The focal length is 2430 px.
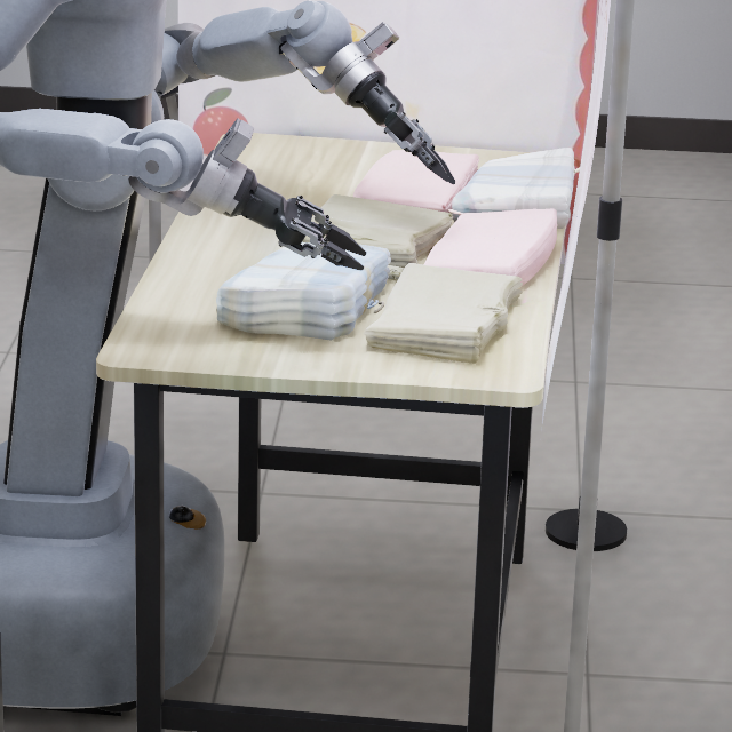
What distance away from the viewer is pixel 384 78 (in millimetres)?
3632

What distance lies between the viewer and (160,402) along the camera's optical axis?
3.339 metres

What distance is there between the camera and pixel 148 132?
10.504 ft

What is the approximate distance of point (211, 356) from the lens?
328.9 cm

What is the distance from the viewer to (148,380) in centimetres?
324.8

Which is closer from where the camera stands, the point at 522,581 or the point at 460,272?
the point at 460,272

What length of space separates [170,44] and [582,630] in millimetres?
1224

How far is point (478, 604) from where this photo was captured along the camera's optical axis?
11.120 ft

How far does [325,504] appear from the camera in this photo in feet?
14.910

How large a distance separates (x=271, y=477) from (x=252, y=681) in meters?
0.752

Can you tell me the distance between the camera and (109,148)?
320.6 cm

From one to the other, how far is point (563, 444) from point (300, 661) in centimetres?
100.3

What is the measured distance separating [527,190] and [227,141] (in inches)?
28.88

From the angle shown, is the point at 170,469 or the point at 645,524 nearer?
the point at 170,469

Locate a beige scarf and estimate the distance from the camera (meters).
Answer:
[452, 301], 3.415 meters

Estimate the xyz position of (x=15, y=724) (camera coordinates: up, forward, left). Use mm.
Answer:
(-561, 3813, 549)

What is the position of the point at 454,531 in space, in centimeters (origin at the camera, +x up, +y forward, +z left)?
(-30.3, 446.2, -16.2)

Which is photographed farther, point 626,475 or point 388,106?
point 626,475
